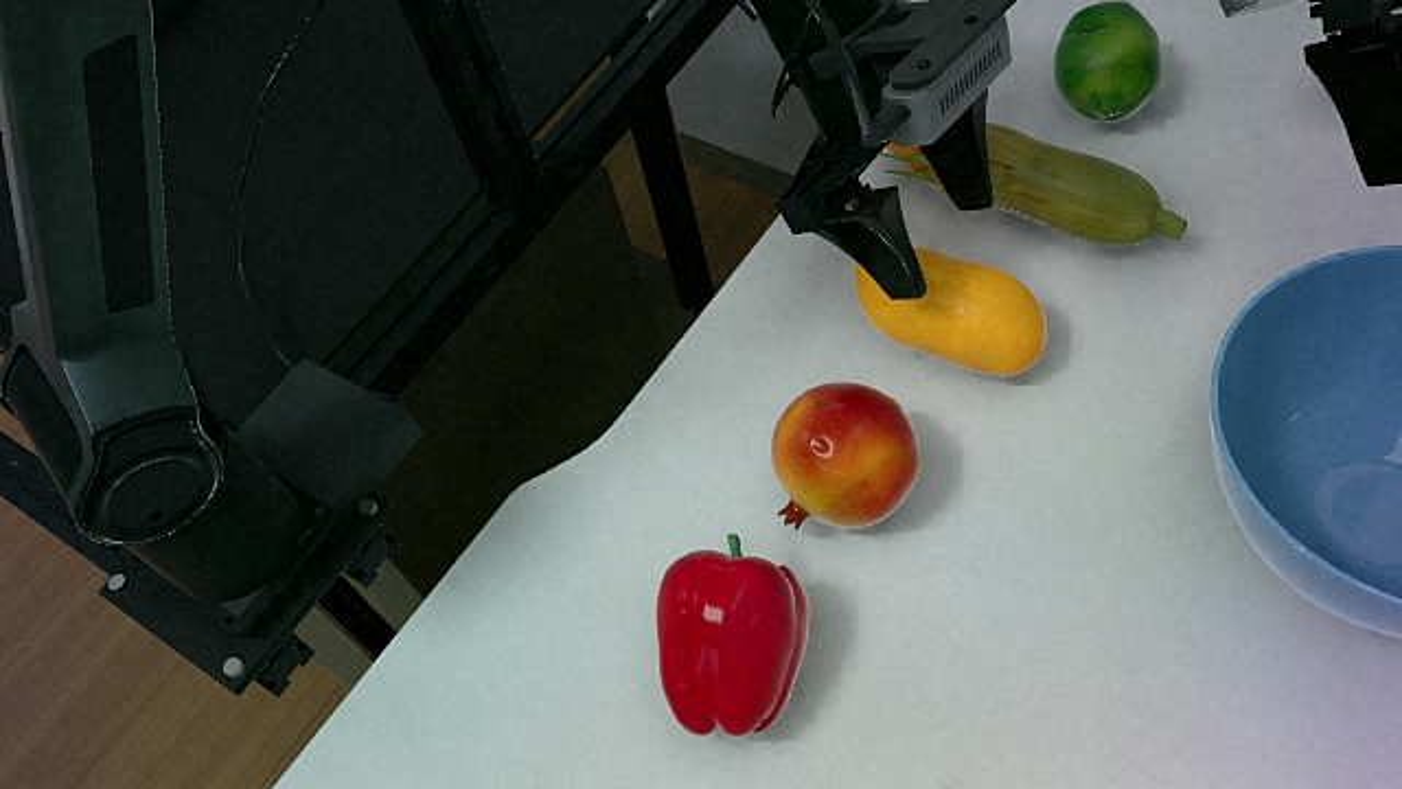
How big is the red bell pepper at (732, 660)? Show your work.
Actual span ≈ 10.1 cm
Endpoints: (732, 533), (732, 735)
Apparent span = 735 - 533 = 202 px
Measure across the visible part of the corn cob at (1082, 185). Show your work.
Actual span ≈ 4.9 cm
Endpoints: (1066, 234), (1093, 155)
Apparent span = sqrt((1093 - 1066)^2 + (234 - 155)^2) = 83 px
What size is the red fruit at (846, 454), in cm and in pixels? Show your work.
Actual span ≈ 7.7 cm
Endpoints: (771, 457), (919, 452)
Apparent span = sqrt((919 - 771)^2 + (457 - 452)^2) = 148 px
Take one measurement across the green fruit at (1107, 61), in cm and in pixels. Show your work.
Actual span ≈ 6.6 cm
Endpoints: (1054, 61), (1163, 61)
Apparent span = 1163 - 1054 = 109 px
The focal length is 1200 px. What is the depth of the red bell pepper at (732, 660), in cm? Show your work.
Depth = focal length * actual span / apparent span = 1200 * 10.1 / 202 = 60.0 cm
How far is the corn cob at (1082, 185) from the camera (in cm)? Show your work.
Depth = focal length * actual span / apparent span = 1200 * 4.9 / 83 = 70.8 cm
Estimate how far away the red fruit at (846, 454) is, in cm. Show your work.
Depth = focal length * actual span / apparent span = 1200 * 7.7 / 148 = 62.4 cm
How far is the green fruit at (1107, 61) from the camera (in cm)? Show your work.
Depth = focal length * actual span / apparent span = 1200 * 6.6 / 109 = 72.7 cm
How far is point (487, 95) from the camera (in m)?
0.736
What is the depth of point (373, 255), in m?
0.801
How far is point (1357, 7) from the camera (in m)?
0.526
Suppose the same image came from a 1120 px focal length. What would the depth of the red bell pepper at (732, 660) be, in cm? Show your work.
Depth = focal length * actual span / apparent span = 1120 * 10.1 / 202 = 56.0 cm
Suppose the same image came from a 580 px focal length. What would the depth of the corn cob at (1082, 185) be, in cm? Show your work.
Depth = focal length * actual span / apparent span = 580 * 4.9 / 83 = 34.2 cm
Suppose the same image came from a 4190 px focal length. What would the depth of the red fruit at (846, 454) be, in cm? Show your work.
Depth = focal length * actual span / apparent span = 4190 * 7.7 / 148 = 218.0 cm
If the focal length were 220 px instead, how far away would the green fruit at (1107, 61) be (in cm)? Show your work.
Depth = focal length * actual span / apparent span = 220 * 6.6 / 109 = 13.3 cm
